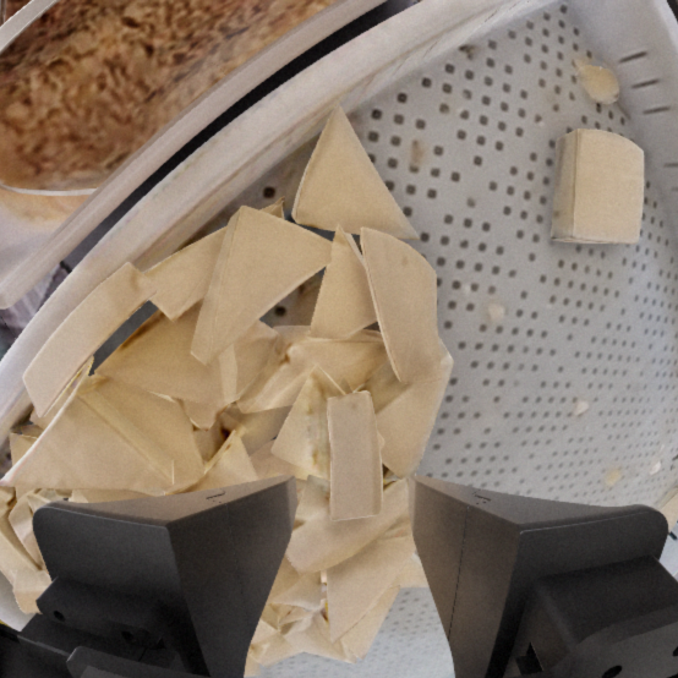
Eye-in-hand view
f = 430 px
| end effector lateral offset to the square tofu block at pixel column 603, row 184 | right 0.12 m |
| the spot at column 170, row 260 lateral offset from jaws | left 0.06 m |
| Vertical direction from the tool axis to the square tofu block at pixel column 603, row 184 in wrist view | up |
